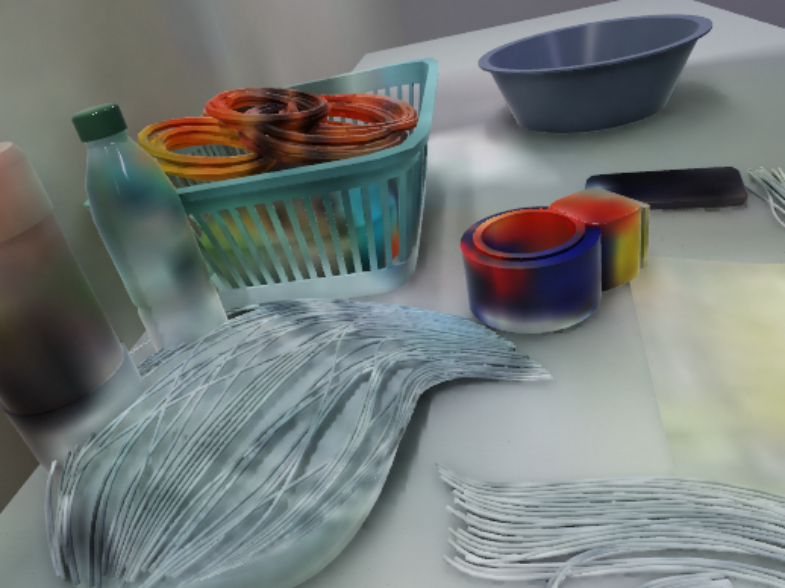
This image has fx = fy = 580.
**Question:** Please estimate how far the basin at (612, 88) lies from the multicoloured tape roll at (608, 250). Roughly is fine.
**Answer:** 37 centimetres

**Question:** How much length does the multicoloured tape roll at (608, 250) have? Roughly is fine.
**Answer:** 15 centimetres

**Question:** From this vantage point, how far off is the basin? Roughly is fine.
**Answer:** 70 centimetres

